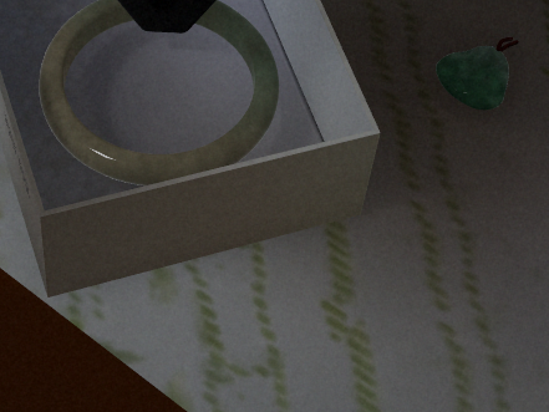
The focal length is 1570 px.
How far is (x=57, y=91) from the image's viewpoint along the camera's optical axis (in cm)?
46.3

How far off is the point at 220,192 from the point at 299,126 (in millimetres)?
63

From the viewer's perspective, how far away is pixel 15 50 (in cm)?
49.9

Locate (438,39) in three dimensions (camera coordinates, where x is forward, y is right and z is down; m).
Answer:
(0.516, 0.054, -0.055)

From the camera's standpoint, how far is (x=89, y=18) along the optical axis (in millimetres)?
478

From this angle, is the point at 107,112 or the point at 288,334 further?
the point at 107,112

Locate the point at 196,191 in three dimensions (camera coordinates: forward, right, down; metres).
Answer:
(0.433, -0.022, -0.004)

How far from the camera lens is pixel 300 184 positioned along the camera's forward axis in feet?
1.48

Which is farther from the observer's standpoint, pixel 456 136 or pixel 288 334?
pixel 456 136

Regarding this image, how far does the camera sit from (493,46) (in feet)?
1.70

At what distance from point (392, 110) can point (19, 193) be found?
122 millimetres

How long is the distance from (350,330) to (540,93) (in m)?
0.11

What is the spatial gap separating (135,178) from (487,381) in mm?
117

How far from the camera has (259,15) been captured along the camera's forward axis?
0.51 metres

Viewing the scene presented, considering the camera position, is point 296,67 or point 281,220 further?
point 296,67

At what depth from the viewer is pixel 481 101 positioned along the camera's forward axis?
0.50m

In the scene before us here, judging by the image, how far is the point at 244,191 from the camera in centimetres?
44.2
